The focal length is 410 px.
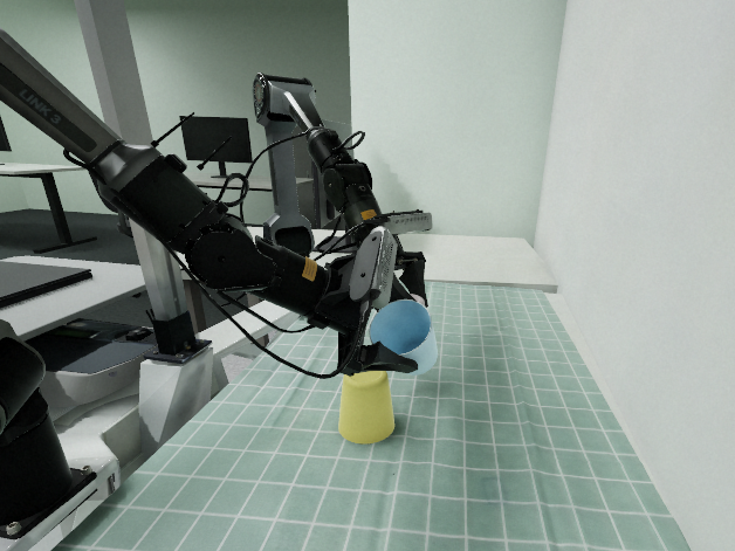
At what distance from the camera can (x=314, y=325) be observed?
1.433 ft

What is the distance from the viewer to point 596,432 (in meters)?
0.514

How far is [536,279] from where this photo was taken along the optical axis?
3.783 ft

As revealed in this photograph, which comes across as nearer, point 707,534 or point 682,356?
point 707,534

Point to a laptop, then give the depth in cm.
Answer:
[0, 288], 81.8 cm

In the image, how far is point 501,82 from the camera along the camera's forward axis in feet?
5.093

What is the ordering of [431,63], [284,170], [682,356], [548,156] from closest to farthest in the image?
[682,356], [284,170], [548,156], [431,63]

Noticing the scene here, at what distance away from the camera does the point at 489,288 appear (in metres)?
1.079

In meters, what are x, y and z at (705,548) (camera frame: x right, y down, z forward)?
(0.313, 0.253, 0.323)

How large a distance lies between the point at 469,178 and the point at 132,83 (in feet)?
4.263

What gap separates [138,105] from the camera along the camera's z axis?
0.620m

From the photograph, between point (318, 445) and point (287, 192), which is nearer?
point (318, 445)

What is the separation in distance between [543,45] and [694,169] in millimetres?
1289

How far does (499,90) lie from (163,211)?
4.952ft

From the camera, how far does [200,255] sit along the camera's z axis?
0.380 metres

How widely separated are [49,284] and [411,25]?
4.611ft

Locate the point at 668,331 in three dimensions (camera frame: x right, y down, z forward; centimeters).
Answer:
(35.8, 6.7, 44.1)

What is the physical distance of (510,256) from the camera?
1.389 m

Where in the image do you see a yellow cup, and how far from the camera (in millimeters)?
[371, 417], 512 millimeters
